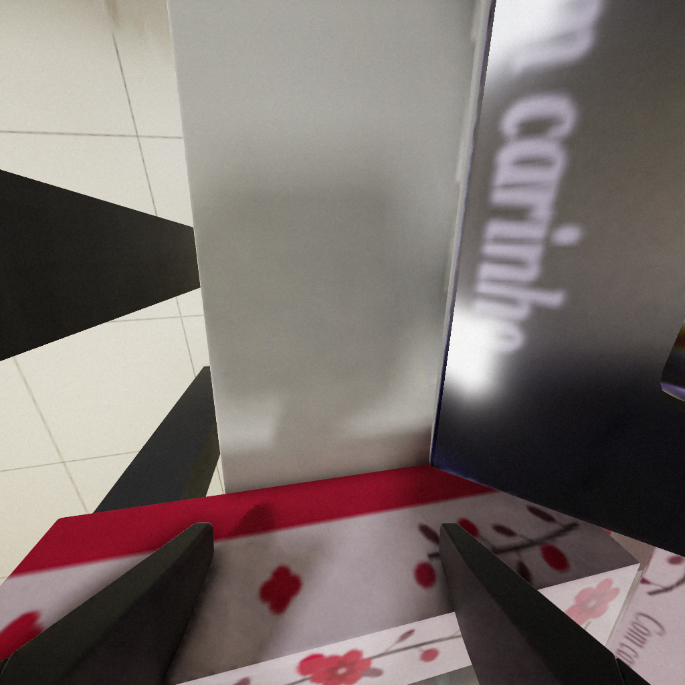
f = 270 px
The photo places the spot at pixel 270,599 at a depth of sixty-five millimetres.
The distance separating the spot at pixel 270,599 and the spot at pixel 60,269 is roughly three hundred forty-eight millimetres.
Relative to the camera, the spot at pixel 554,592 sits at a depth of sixty-nine millimetres.
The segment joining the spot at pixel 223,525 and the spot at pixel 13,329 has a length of two hundred seventy-one millimetres.
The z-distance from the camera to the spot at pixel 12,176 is two hundred sixteen millimetres.
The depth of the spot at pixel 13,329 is two hundred fifteen millimetres.
